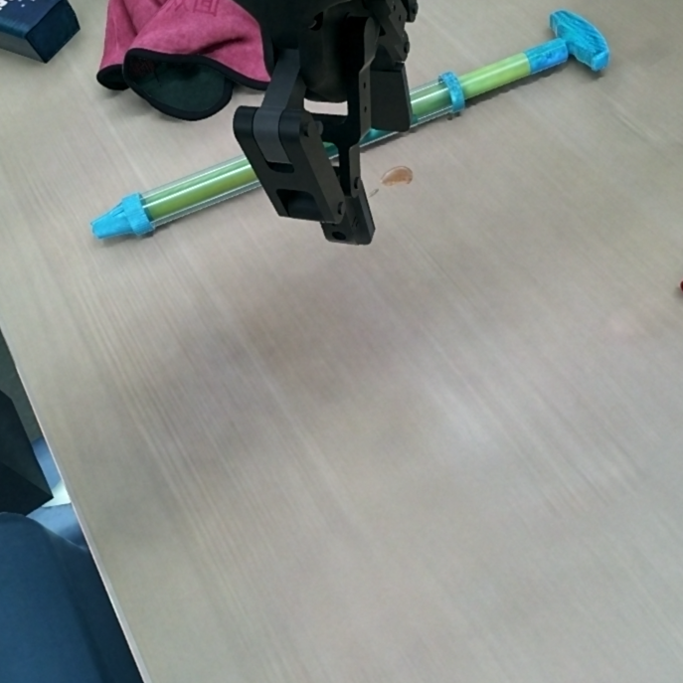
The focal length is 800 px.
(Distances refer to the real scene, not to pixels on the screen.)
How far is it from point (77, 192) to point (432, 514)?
1.306 ft

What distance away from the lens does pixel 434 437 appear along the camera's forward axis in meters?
0.494

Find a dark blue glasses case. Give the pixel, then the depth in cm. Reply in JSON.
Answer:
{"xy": [40, 18], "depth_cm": 72.5}

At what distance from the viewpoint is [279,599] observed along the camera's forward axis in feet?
1.516

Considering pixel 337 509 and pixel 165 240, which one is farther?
pixel 165 240

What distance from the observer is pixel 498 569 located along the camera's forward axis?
44.8 centimetres

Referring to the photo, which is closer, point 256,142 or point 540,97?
point 256,142

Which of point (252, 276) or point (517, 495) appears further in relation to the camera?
point (252, 276)

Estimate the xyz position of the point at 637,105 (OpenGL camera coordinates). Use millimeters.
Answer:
(223, 177, -596)

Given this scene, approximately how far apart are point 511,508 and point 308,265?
22.5 centimetres

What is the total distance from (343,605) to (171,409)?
177mm

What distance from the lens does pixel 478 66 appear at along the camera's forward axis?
64.7 cm

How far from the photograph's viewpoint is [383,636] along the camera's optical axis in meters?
0.442

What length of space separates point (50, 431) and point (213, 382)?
0.116m

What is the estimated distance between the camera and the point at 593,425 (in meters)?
0.479

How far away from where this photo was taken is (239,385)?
538 mm

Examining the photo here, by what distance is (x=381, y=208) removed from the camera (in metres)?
0.592

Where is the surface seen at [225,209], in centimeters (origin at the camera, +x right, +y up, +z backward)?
(-9.0, 10.2, -61.9)
